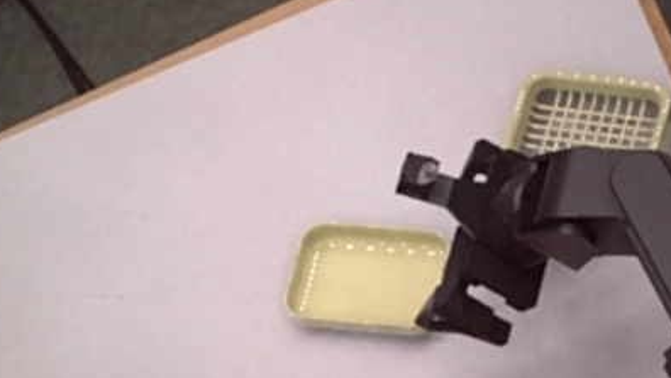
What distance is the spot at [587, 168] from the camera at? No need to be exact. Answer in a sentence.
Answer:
From where the picture was taken, the spot at [587, 168] is about 3.2 meters away.
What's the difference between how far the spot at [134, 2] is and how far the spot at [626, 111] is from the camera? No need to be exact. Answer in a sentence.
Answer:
The depth gap between the spot at [626, 111] and the farther spot at [134, 2] is 1.0 meters.
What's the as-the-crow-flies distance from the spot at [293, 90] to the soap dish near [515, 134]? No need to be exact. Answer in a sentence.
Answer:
The straight-line distance between the spot at [293, 90] and the soap dish near [515, 134] is 0.2 meters.
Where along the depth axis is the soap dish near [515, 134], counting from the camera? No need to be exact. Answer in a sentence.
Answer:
From the viewpoint of this photo, the soap dish near [515, 134] is 3.4 meters away.
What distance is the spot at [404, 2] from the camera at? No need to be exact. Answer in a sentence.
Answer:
Looking through the camera, the spot at [404, 2] is about 3.6 meters away.
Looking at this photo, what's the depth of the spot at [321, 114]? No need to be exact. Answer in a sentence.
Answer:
The spot at [321, 114] sits 3.5 meters from the camera.
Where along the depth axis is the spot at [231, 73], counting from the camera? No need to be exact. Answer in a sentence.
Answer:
The distance between the lens and the spot at [231, 73] is 3.6 meters.
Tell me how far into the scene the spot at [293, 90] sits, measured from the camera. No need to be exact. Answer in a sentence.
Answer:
The distance from the camera to the spot at [293, 90] is 3.6 meters.
